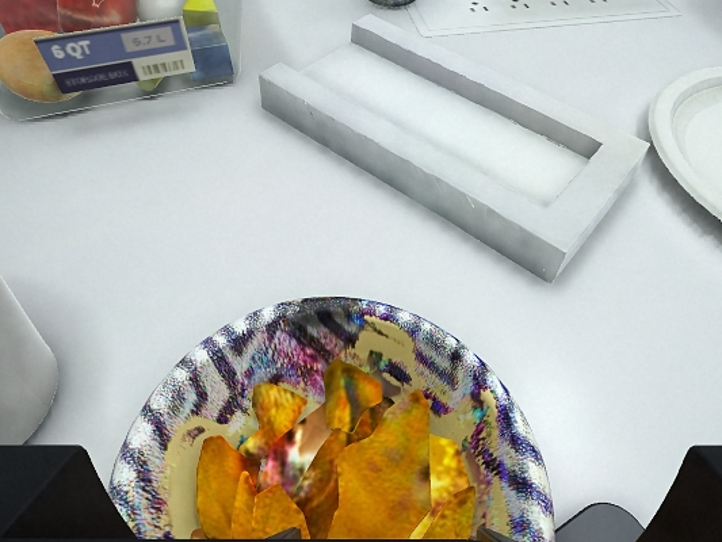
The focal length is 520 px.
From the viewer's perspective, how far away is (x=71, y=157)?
32.6 centimetres

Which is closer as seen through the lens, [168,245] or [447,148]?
[168,245]

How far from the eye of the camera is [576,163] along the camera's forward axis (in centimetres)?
31.8

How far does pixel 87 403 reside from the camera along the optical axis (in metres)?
0.230

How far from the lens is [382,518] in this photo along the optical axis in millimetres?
190

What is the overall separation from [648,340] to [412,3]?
0.354 m

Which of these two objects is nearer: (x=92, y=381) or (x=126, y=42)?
(x=92, y=381)

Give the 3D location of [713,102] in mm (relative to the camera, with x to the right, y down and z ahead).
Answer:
(257, -123, 372)

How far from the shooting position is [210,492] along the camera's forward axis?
193 millimetres

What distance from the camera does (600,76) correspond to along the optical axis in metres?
0.397

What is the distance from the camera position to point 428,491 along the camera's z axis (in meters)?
0.193

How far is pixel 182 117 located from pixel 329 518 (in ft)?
0.895

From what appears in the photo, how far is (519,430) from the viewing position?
185 millimetres

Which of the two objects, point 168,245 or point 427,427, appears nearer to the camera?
point 427,427

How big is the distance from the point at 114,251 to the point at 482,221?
197mm

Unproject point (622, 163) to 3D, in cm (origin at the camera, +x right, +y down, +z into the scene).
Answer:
(15.1, -6.2, 29.6)

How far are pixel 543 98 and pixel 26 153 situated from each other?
1.065ft
